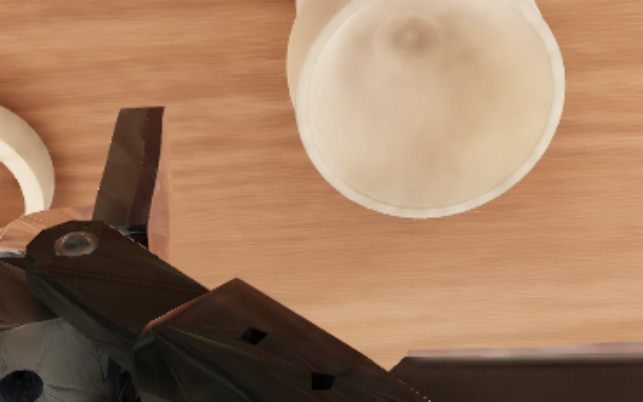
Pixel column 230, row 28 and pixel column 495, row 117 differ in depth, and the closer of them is pixel column 495, row 117.
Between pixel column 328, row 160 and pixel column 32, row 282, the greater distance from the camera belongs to pixel column 328, row 160.
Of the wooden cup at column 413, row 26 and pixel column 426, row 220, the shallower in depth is the wooden cup at column 413, row 26.
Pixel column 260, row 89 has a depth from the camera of 0.238 m.
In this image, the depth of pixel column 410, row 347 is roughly 0.277 m.
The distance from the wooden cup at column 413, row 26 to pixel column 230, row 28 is 0.047 m.
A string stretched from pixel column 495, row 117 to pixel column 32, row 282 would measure 0.106 m.
